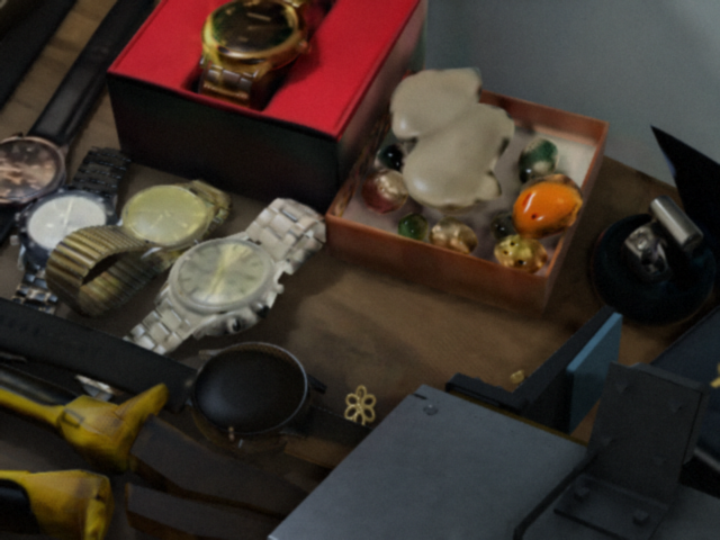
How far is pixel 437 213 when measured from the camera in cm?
56.8

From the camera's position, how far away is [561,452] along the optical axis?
15.99 inches

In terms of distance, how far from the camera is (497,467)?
401 millimetres

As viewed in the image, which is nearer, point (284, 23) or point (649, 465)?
point (649, 465)

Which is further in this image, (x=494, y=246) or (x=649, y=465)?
(x=494, y=246)

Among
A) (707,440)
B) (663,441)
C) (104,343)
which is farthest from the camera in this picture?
(104,343)

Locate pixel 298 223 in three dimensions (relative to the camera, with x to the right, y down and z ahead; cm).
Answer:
(-2.4, -1.9, 54.5)

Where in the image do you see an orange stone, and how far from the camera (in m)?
(564, 197), 0.539 m

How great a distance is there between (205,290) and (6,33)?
0.201 meters

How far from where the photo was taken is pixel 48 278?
0.527 m

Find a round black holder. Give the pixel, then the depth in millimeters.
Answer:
[646, 273], 525 millimeters

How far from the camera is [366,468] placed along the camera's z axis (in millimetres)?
402

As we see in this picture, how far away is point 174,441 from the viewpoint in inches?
19.09

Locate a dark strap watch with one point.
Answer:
[237,411]

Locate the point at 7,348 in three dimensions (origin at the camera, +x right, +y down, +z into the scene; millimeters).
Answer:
(-135, 30, 525)

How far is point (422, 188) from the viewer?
1.750 ft

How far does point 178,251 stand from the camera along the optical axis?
1.848 ft

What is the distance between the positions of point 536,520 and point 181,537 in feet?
0.481

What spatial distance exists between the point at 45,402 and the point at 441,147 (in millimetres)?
182

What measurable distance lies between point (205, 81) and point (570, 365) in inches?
7.82

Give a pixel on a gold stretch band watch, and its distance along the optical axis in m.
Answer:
(180,225), 0.556 m
